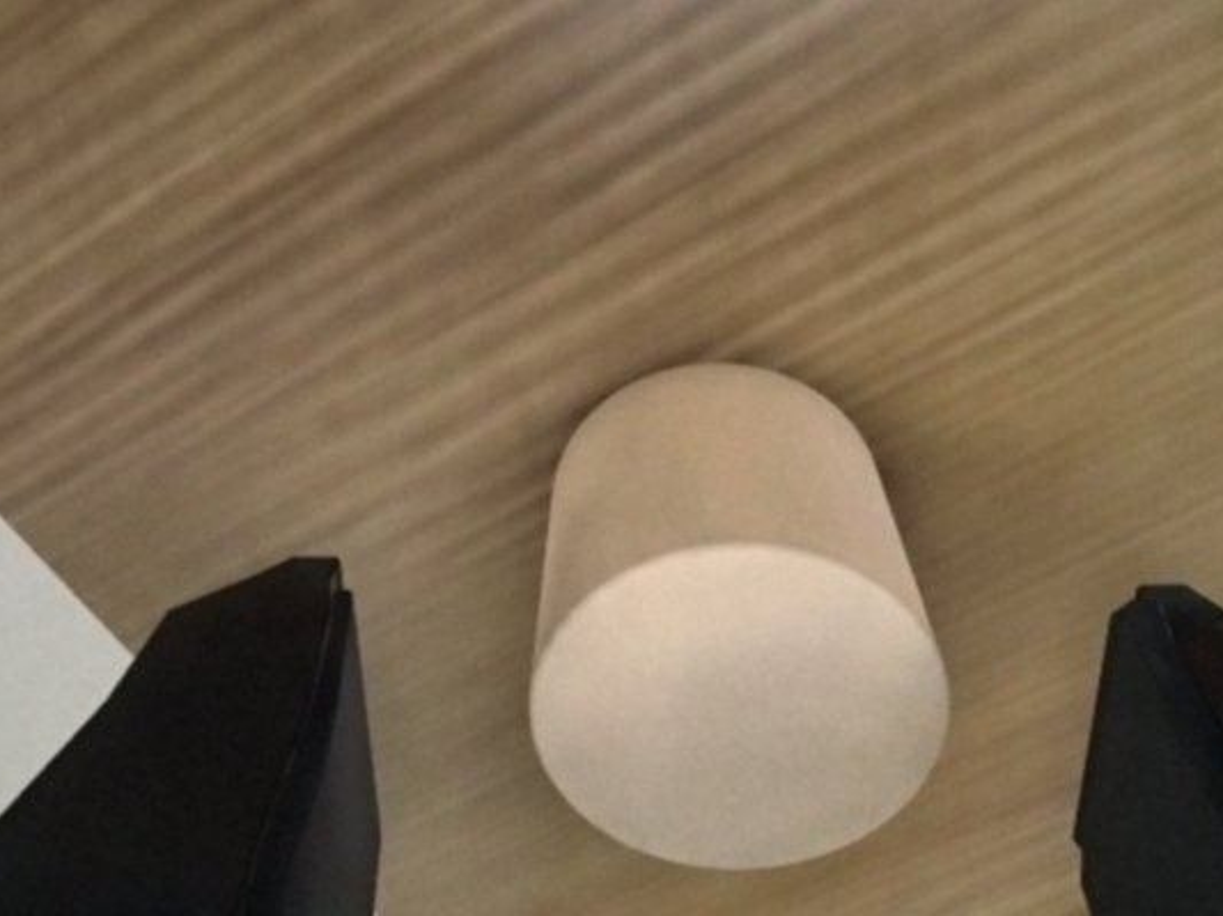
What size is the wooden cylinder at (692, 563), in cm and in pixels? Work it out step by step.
Real span ≈ 4.0 cm
Edges: (632, 383), (791, 862)
Apparent span = sqrt((791 - 632)^2 + (862 - 383)^2) = 505 px
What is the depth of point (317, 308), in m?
0.110
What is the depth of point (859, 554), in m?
0.089
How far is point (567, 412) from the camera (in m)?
0.115
